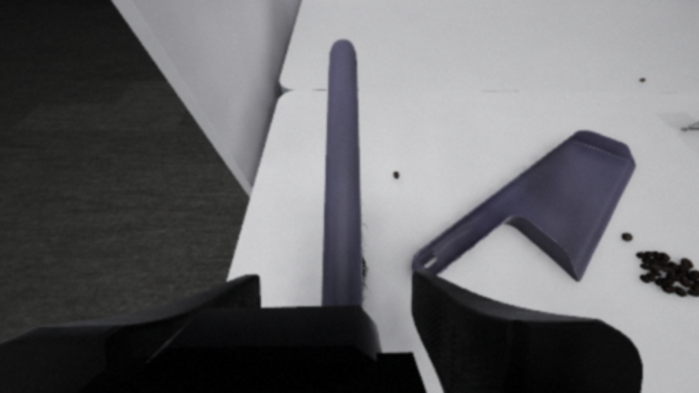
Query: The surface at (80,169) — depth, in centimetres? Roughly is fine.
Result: Approximately 129 centimetres.
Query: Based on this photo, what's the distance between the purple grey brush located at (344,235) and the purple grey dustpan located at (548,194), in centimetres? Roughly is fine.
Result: Straight line: 30 centimetres.
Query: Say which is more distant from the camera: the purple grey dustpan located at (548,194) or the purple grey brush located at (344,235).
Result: That would be the purple grey dustpan.
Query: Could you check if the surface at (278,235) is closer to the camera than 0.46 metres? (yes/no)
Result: Yes
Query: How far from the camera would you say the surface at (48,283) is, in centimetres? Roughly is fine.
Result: Roughly 98 centimetres from the viewpoint.
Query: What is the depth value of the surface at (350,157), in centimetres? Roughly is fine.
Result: Depth: 19 centimetres.
